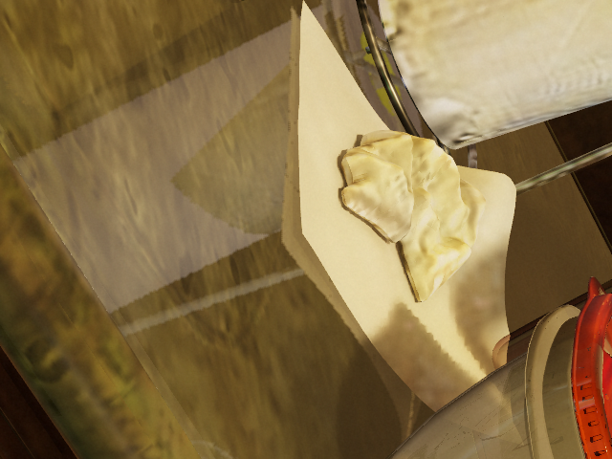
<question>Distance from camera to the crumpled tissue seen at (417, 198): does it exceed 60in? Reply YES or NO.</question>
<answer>NO.</answer>
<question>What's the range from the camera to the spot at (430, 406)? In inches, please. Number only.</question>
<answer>33.2</answer>
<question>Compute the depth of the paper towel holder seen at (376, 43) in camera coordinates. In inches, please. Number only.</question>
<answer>37.4</answer>
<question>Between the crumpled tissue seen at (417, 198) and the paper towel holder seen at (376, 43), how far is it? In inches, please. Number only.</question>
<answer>3.6</answer>
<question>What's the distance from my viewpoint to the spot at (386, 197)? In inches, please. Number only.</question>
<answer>34.0</answer>
